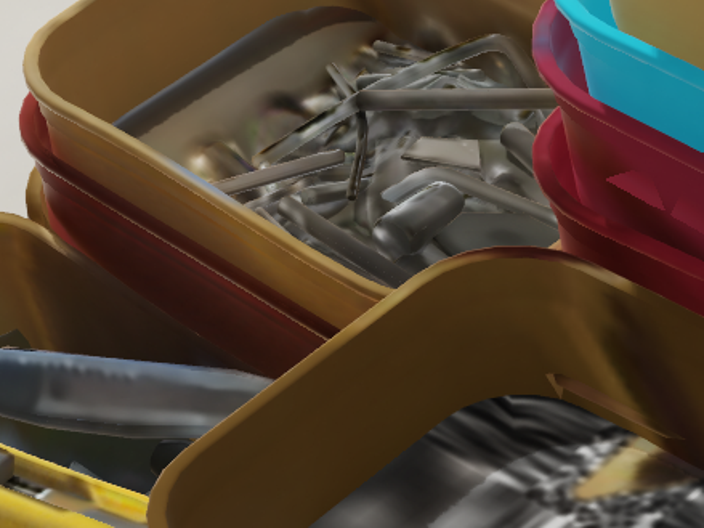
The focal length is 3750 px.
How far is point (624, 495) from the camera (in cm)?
101.7
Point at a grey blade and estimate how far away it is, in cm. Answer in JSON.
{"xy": [135, 400], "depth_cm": 114.6}
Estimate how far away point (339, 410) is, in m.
1.02
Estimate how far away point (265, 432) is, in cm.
100.3
